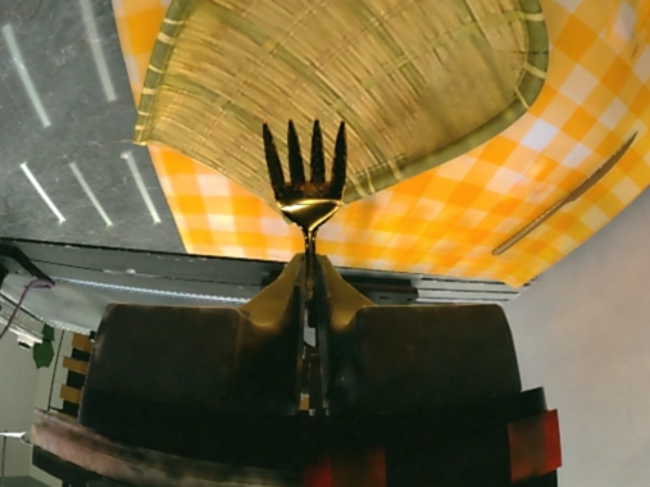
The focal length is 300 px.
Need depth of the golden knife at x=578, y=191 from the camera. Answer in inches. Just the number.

8.7

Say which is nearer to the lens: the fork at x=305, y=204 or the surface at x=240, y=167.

fork at x=305, y=204

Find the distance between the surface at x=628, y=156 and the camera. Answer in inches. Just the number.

6.9

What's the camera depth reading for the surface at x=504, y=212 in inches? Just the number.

10.0

